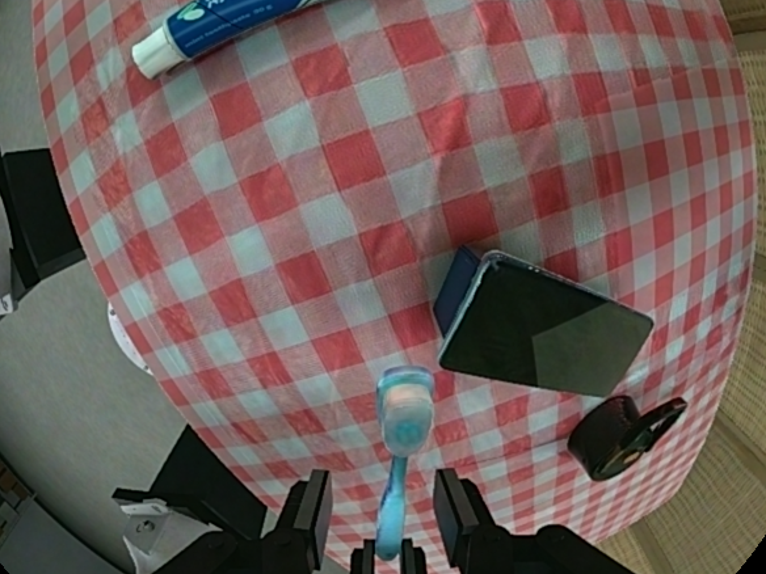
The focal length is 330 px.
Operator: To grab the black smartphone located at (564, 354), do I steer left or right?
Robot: right
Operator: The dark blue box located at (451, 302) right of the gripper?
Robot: yes
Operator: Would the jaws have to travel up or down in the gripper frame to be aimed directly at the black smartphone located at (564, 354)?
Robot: up
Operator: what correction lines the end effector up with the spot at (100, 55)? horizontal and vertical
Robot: 22.4 centimetres left, then 25.9 centimetres up
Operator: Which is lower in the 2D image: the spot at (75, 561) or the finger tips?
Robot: the spot at (75, 561)
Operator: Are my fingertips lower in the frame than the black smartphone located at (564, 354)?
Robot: yes
